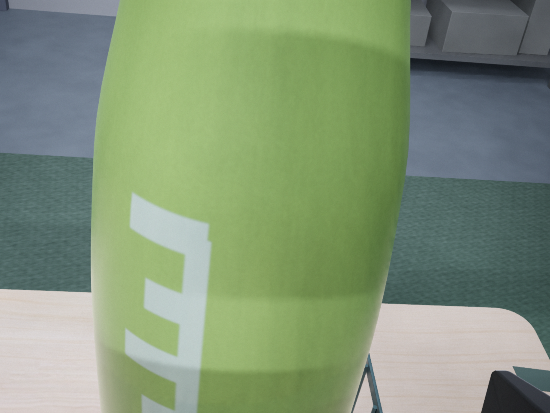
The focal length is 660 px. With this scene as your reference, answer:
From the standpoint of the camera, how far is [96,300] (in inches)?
5.72

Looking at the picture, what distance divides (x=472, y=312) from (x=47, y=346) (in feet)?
1.118

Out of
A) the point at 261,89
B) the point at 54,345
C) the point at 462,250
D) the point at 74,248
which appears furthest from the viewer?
the point at 462,250

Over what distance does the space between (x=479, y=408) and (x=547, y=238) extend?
1504 millimetres

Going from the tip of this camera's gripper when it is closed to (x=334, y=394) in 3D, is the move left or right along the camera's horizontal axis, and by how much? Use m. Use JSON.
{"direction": "right", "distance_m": 0.020}

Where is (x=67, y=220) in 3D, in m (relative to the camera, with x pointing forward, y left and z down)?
(1.705, 0.537, 0.037)

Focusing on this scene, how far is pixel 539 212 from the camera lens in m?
1.952

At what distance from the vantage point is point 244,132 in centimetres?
10.5

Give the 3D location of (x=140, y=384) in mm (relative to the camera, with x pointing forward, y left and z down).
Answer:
(141, 29, 38)

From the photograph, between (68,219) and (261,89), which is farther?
(68,219)

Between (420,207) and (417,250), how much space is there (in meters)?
0.210

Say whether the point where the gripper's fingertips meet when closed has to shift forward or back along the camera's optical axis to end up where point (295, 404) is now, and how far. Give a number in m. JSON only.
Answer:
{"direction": "forward", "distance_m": 0.023}

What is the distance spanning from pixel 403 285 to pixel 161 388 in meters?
1.533

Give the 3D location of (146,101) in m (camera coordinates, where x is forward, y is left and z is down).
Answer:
(0.110, 0.021, -0.017)

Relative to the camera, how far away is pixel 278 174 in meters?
0.108

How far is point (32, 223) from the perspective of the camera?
5.526ft

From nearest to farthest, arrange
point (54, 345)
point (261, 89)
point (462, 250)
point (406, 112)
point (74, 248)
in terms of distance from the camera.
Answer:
1. point (261, 89)
2. point (406, 112)
3. point (54, 345)
4. point (74, 248)
5. point (462, 250)

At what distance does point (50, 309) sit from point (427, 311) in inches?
11.98

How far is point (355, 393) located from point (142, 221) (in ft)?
0.254

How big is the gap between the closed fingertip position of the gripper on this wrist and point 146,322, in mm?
24

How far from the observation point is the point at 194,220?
0.371 feet

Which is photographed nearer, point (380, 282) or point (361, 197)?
point (361, 197)

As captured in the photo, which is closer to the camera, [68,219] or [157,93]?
[157,93]

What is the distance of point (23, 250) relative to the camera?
1596mm

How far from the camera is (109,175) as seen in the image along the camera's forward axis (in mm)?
122

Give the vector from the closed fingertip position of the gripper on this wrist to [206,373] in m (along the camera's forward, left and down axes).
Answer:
(0.014, 0.007, 0.001)

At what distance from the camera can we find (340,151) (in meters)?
0.110
